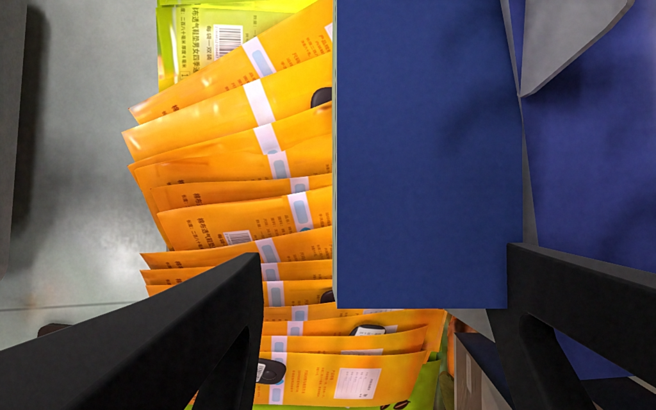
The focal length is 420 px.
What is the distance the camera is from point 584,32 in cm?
5.7

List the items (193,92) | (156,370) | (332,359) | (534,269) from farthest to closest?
1. (332,359)
2. (193,92)
3. (534,269)
4. (156,370)

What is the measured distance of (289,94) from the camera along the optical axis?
387 millimetres

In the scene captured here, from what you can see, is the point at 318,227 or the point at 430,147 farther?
the point at 318,227

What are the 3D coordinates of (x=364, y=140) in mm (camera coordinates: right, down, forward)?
(6, -11, 73)

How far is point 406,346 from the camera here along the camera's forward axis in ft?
1.57

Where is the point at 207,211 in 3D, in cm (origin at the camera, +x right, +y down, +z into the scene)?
(-11.0, 0.6, 38.7)

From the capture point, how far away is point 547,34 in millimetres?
65

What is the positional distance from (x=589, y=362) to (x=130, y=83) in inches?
29.04

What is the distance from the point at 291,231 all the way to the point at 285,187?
51mm

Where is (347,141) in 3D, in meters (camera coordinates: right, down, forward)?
(0.003, -0.011, 0.073)

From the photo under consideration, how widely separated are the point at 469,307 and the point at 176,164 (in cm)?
35.8

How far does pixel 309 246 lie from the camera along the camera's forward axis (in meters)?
0.41

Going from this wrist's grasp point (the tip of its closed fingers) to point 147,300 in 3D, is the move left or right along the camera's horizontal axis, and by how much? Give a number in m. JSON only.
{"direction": "left", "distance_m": 0.029}

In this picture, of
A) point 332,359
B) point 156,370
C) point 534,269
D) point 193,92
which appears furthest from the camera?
point 332,359

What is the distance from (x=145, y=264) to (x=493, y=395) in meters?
0.61

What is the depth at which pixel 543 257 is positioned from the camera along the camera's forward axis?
6.0 cm

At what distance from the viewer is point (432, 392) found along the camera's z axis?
550mm

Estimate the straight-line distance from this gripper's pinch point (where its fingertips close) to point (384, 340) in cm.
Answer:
40.5

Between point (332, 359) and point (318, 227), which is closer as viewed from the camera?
point (318, 227)

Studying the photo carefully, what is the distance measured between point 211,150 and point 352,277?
332 millimetres

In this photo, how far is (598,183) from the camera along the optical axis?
74 mm

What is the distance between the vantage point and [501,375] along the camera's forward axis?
0.662 feet

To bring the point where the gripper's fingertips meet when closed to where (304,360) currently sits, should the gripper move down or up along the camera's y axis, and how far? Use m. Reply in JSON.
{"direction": "down", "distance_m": 0.155}

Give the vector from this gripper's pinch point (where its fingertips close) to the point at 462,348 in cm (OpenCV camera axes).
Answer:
(7.0, 7.1, 16.7)

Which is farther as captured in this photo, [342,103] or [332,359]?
[332,359]

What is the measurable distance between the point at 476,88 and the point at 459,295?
36mm
